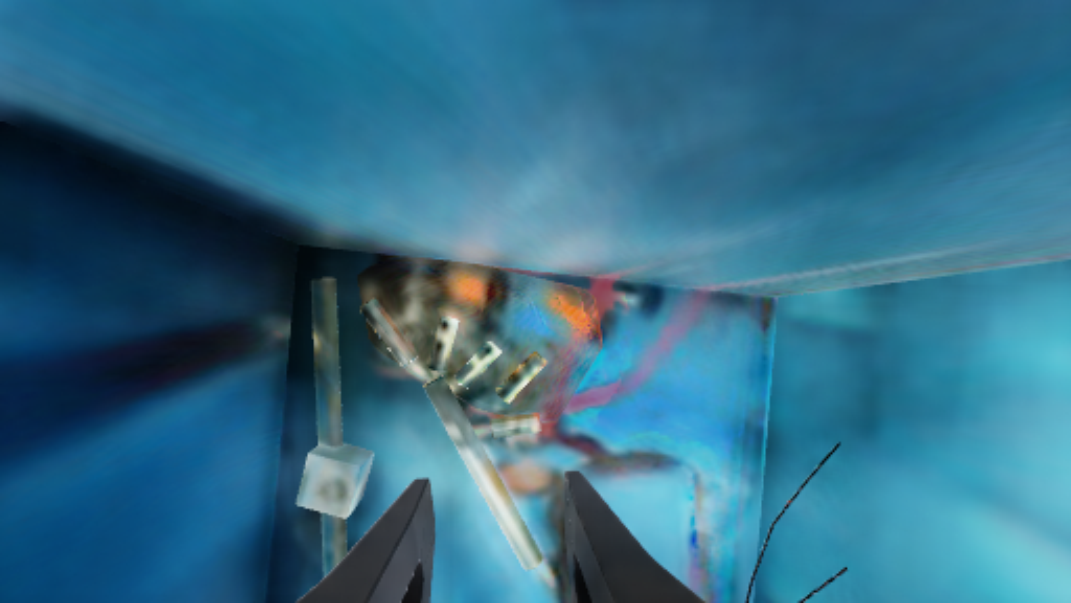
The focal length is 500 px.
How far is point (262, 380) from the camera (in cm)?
10.1
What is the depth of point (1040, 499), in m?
0.062
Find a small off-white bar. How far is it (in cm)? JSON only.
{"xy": [482, 356], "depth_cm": 10.9}
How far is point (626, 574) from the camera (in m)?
0.063
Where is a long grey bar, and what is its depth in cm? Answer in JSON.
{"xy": [498, 495], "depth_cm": 10.9}
